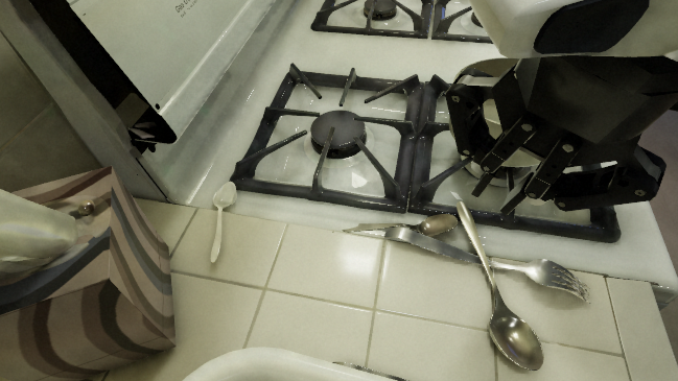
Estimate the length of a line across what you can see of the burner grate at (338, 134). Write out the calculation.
Real span ~ 22.7 cm
Opposite edges: (260, 123), (415, 145)
Span in the image = sqrt((415 - 260)**2 + (145 - 123)**2) = 157 px
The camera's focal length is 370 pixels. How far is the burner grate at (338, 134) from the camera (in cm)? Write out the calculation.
Distance from the camera = focal length * real span / span in the image = 370 * 22.7 / 157 = 53.5 cm
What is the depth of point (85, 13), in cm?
28.9
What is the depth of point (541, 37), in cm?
12.1
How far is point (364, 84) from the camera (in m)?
0.607
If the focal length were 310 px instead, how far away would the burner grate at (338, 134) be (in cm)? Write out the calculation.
Distance from the camera = focal length * real span / span in the image = 310 * 22.7 / 157 = 44.8 cm
